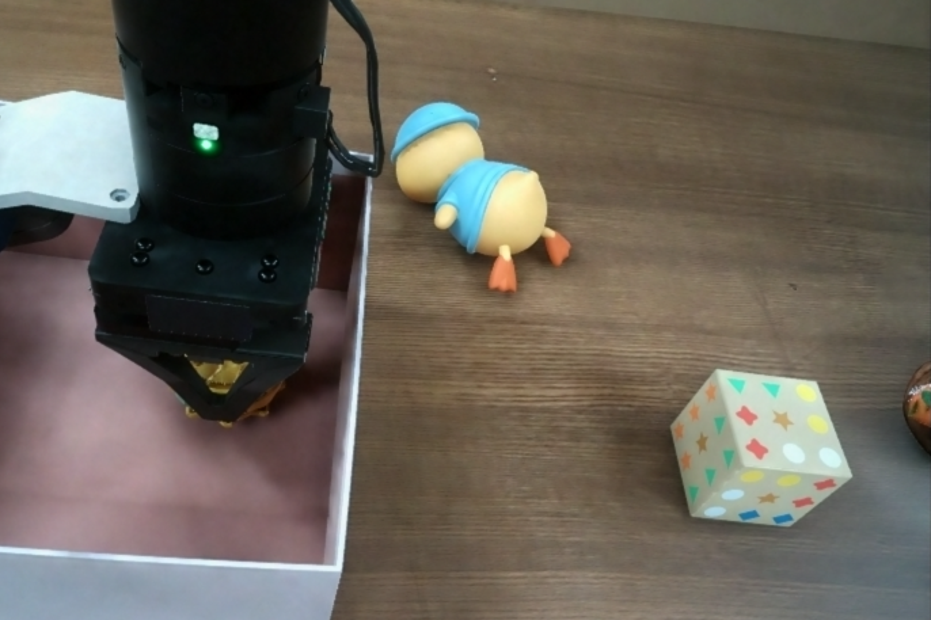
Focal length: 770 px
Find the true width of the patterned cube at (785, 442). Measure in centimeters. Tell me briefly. 7.4 centimetres, roughly.
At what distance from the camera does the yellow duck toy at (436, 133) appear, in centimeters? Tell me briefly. 43.2 centimetres.
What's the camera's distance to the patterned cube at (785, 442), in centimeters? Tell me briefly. Estimated at 32.7 centimetres.
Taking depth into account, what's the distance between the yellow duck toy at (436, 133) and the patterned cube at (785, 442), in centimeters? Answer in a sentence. The distance is about 23.7 centimetres.
